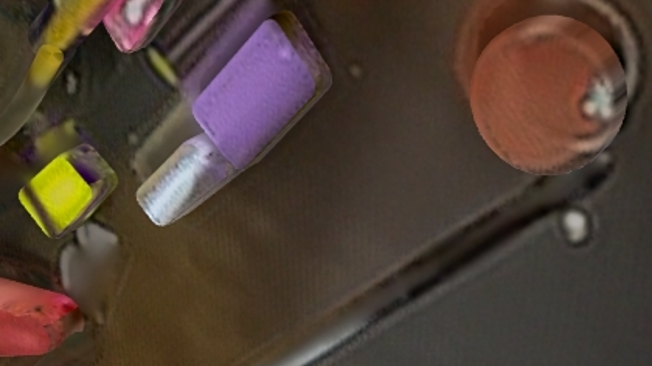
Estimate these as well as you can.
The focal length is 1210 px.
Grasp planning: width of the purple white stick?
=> Side to side, the width of the purple white stick is about 2.0 centimetres.
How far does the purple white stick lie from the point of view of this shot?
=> Relative to the camera, the purple white stick sits at a depth of 27.5 centimetres.
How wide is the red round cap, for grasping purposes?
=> Edge to edge, the red round cap spans 3.1 centimetres.
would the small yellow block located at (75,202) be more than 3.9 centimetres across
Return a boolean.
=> False
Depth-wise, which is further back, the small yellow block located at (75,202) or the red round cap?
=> Between the small yellow block located at (75,202) and the red round cap, the object deeper in the scene is the small yellow block.
